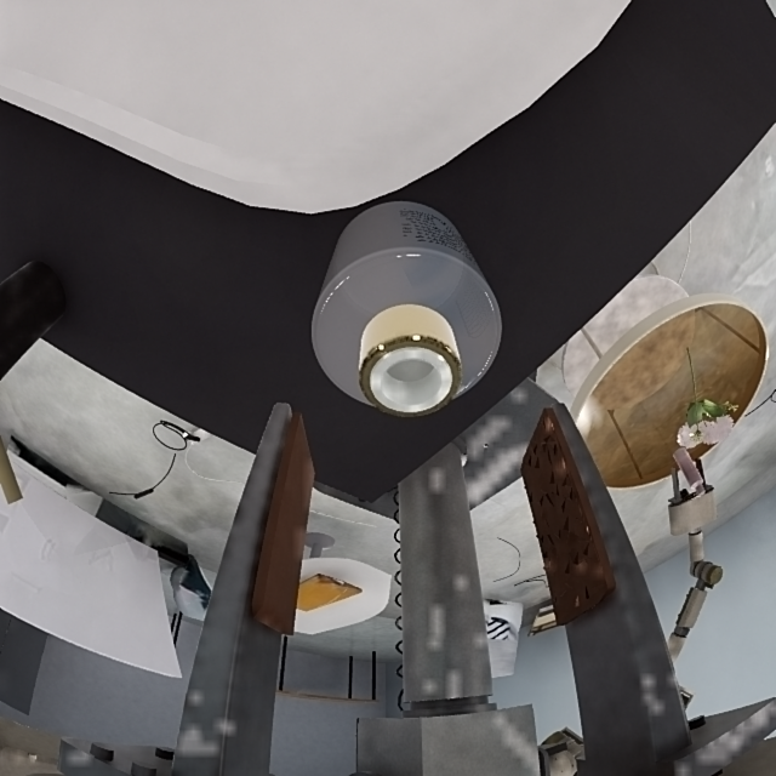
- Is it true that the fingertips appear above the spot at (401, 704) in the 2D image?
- Yes.
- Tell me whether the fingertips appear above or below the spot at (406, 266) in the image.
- Below.
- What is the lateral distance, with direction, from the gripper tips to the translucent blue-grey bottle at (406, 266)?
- Left: 0.003 m.
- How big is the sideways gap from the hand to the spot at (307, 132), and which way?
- Left: 0.044 m.
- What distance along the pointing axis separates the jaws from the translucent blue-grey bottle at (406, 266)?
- Approx. 0.043 m.
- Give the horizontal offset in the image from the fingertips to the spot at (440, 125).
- Right: 0.013 m.
